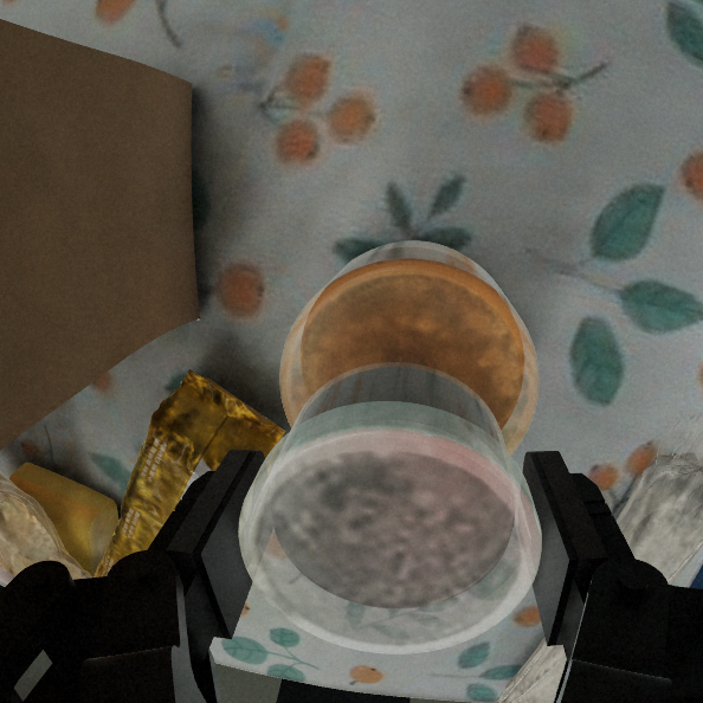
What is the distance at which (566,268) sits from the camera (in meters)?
0.196

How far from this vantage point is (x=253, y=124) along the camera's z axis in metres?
0.197

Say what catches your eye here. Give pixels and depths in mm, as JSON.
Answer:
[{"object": "straws", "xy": [663, 517], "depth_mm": 184}]

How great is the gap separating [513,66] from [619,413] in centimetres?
16.6

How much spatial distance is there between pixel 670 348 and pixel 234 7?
0.251 metres

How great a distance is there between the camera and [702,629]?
0.051m

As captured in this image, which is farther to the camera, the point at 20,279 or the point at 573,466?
the point at 573,466

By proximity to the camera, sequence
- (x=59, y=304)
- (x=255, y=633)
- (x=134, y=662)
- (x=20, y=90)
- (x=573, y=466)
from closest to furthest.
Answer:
(x=134, y=662), (x=20, y=90), (x=59, y=304), (x=573, y=466), (x=255, y=633)

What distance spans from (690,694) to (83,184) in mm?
197

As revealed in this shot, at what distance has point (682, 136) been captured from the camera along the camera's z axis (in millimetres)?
169

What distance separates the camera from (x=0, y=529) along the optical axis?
0.727 feet

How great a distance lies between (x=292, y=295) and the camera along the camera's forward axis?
0.217 metres

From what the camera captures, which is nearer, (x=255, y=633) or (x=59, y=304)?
(x=59, y=304)

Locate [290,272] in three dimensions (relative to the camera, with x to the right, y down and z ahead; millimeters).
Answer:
(-27, -34, 214)

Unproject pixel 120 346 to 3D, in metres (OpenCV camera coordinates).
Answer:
(-0.083, -0.003, 0.166)

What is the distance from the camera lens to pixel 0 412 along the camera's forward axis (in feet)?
0.354

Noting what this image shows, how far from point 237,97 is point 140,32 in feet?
0.212

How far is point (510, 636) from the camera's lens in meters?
0.272
